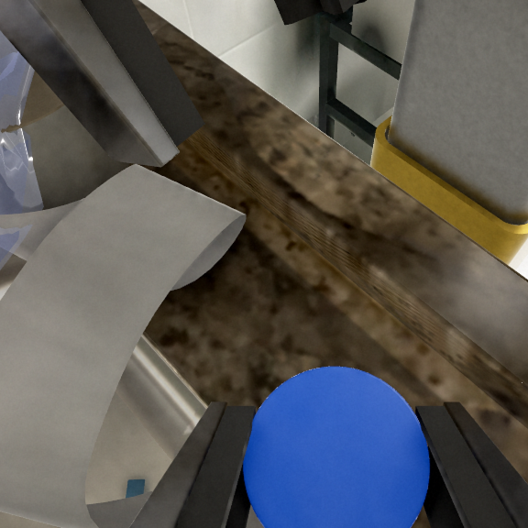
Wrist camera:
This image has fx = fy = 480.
- Where's the curled strip located at x=53, y=352 relative to the claw, left or right?
- Left
- what depth is the curled strip located at x=53, y=352 at
Use cm.
- Approximately 15.8 cm
- In this wrist-cam shot, should you move up or down to point straight at the curled strip located at x=53, y=352?
- Up
